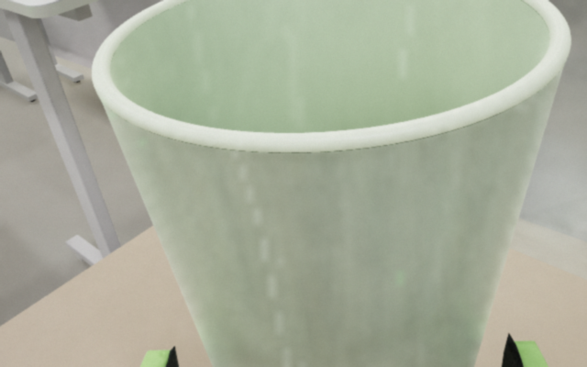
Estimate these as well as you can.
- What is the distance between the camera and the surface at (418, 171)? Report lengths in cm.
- 7.5 cm
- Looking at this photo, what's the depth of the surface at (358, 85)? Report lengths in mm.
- 154 mm
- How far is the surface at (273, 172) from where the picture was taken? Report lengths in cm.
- 7.4 cm
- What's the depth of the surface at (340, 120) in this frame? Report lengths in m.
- 0.161 m
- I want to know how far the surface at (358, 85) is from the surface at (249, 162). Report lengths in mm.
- 87 mm
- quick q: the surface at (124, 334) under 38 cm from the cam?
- yes
